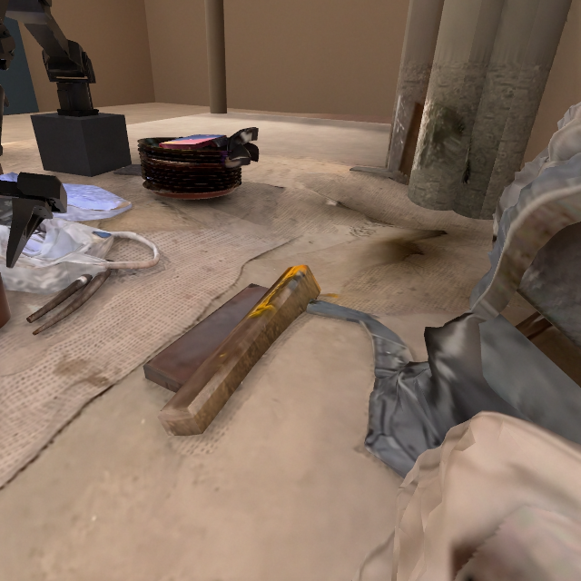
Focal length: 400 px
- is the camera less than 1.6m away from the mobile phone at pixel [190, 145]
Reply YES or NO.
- YES
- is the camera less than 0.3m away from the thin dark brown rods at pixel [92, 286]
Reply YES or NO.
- NO
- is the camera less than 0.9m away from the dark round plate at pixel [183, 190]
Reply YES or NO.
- YES
